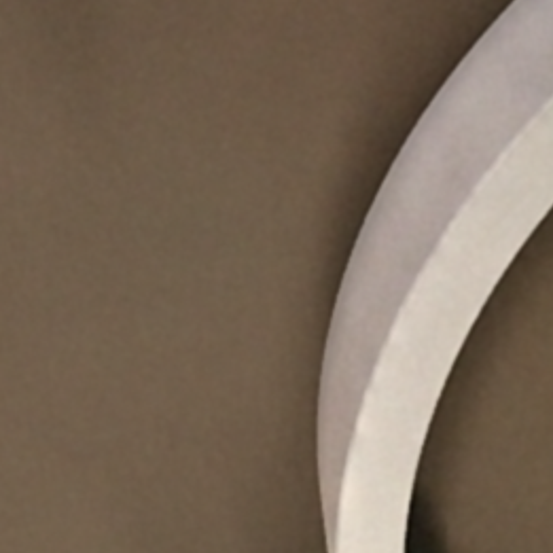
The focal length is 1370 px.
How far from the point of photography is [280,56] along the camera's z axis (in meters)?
0.14

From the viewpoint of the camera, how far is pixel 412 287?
0.427 feet

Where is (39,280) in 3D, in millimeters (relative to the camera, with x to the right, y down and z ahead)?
(-27, 0, 155)

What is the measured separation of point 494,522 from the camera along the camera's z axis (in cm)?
17.4

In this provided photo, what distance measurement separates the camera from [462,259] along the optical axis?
0.13 m

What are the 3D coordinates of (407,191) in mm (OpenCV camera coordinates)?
(13, -9, 141)

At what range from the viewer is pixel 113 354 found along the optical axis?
160 mm

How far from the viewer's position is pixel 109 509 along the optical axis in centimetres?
17.0

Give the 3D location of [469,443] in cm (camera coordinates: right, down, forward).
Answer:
(2.3, 2.0, 16.8)

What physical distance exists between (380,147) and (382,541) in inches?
1.64

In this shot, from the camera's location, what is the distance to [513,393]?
0.17 m

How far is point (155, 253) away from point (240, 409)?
23 mm

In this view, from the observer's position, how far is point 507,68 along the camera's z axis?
133 mm

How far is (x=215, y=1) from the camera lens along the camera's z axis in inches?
5.54
